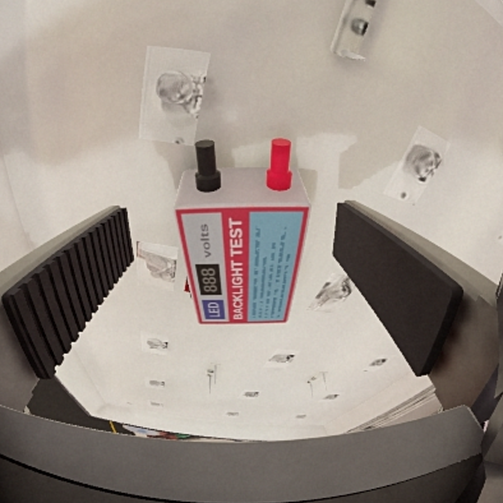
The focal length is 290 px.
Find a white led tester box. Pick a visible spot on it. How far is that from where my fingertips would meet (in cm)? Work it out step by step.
Where the fingertips would meet: at (232, 220), depth: about 11.0 cm
White led tester box: at (241, 284), depth: about 14.6 cm
Forward = object depth - fingertip depth = 14.6 - 11.0 = 3.6 cm
Right of the fingertips: about 0.6 cm
Down from the fingertips: about 2.6 cm
Straight-line distance = sqrt(forward^2 + right^2 + down^2) = sqrt(3.6^2 + 0.6^2 + 2.6^2) = 4.5 cm
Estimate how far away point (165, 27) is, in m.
0.084
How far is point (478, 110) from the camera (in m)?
0.092
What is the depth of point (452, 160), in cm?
11.7
